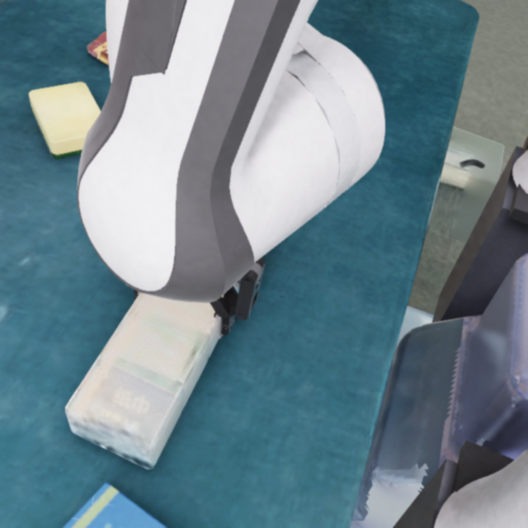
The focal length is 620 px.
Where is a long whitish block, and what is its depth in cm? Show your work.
Pixel: (118, 384)
Opposite edges: (103, 349), (191, 393)
Span in pixels = sqrt((191 - 103)^2 + (393 - 349)^2) = 98 px
True span: about 8.3 cm
Depth = focal length * true span / span in pixels = 620 * 8.3 / 98 = 52.5 cm
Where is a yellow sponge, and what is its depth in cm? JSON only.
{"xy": [74, 106], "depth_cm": 76.9}
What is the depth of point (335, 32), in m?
1.014
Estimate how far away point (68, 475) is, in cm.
49.9
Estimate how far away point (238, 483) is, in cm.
51.0
